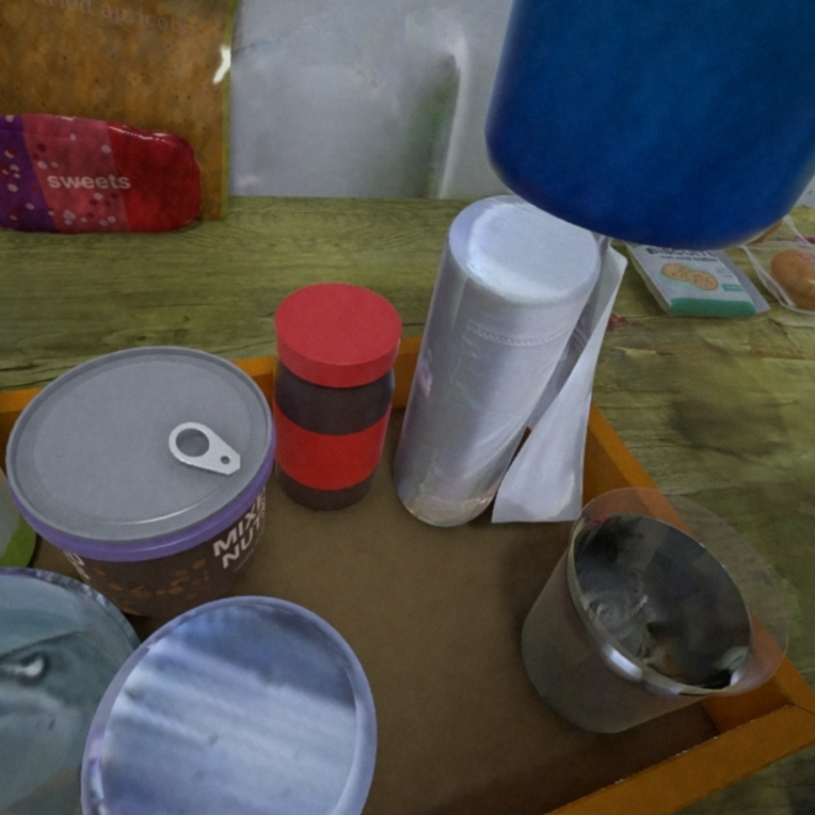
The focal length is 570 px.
**Question:** I'd like to know the width of the clear container seen at (686, 591). (in cm) A rough figure will do.
**Answer:** I'd put it at 10 centimetres.

